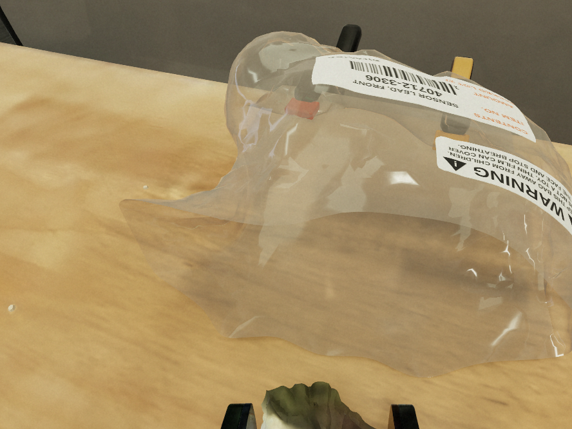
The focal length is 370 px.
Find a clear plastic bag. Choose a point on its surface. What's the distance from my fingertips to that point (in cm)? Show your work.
Where the fingertips would meet: pixel (322, 418), depth ≈ 11.6 cm
Clear plastic bag: pixel (426, 171), depth ≈ 14.4 cm
Forward = object depth − fingertip depth = 14.4 − 11.6 = 2.8 cm
Right of the fingertips ≈ 4.0 cm
Down from the fingertips ≈ -8.4 cm
Distance = √(forward² + right² + down²) = √(2.8² + 4.0² + (-8.4)²) = 9.7 cm
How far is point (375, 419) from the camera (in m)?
0.168
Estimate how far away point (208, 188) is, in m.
0.263
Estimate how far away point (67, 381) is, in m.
0.181
